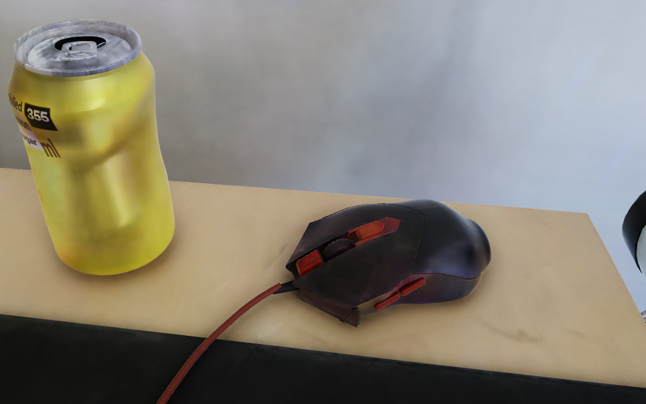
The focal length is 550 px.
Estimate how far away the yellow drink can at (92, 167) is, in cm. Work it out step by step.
Real size ≈ 12.9 cm
Opposite edges: (72, 19), (107, 275)
Apparent size = √((107 − 72)² + (275 − 19)²) = 258 px
Depth = focal length × real size ÷ apparent size = 550 × 12.9 ÷ 258 = 27.5 cm
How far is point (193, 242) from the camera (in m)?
0.330
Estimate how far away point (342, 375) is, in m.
0.261
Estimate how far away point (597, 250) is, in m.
0.349
